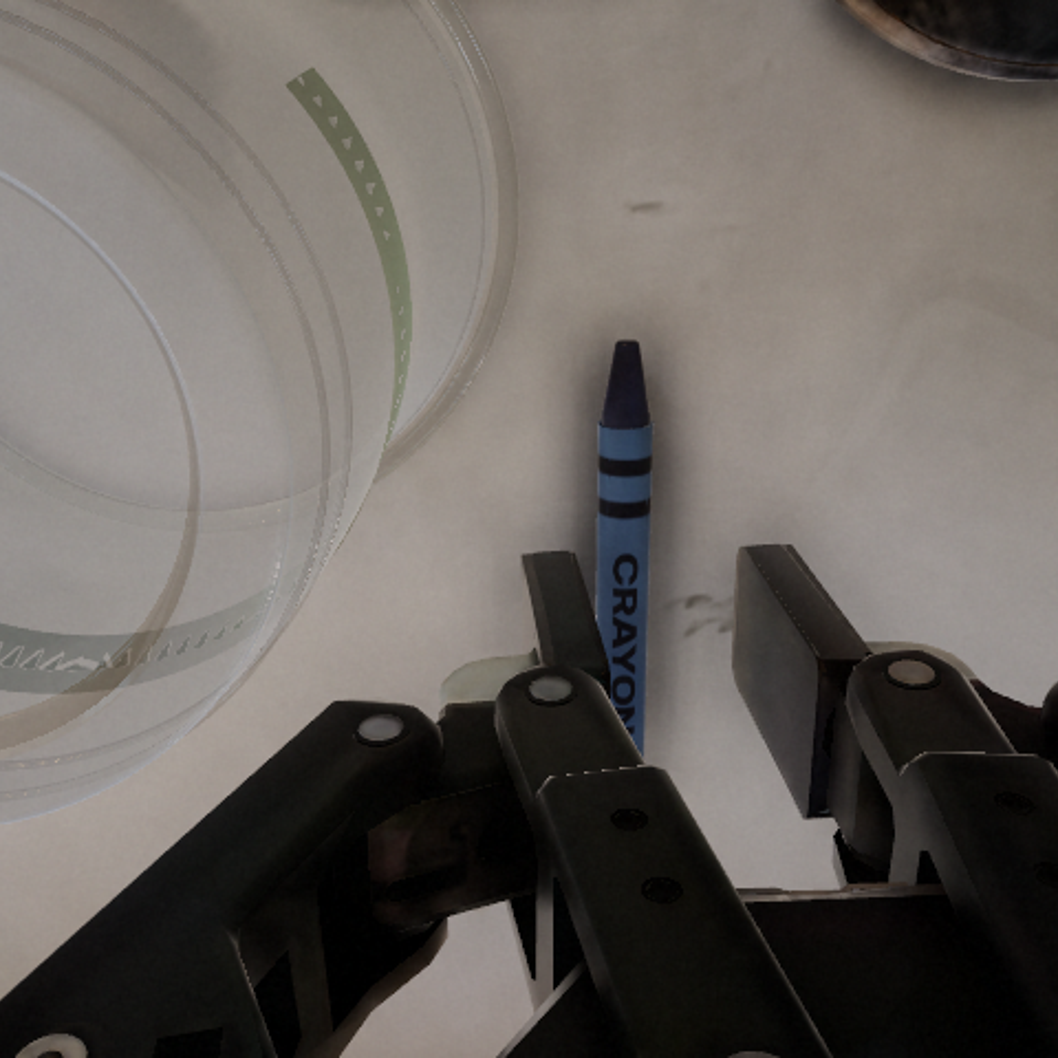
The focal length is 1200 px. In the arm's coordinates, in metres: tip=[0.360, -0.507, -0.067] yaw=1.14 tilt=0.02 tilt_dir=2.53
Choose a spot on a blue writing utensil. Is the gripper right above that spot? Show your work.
Blue writing utensil: pixel (613, 435)
Where the gripper would land: (634, 576)
Gap right in the image ~ -0.004 m
Gap up in the image ~ 0.022 m
Image right, in the arm's axes = (cos(yaw), sin(yaw)) = (cos(1.14), sin(1.14)) = (0.418, 0.909)
Image up, in the arm's axes = (-sin(yaw), cos(yaw)) = (-0.909, 0.418)
Move = gap right * image right + gap up * image up = -0.004 * (0.418, 0.909) + 0.022 * (-0.909, 0.418) = (-0.022, 0.006) m
Goal = tip + move = (0.360, -0.507) + (-0.022, 0.006) = (0.338, -0.501) m
Distance to move = sqrt((-0.022)**2 + 0.006**2) = 0.023 m
Lined up (within 0.02 m)? 0.023 >= 0.02, so no
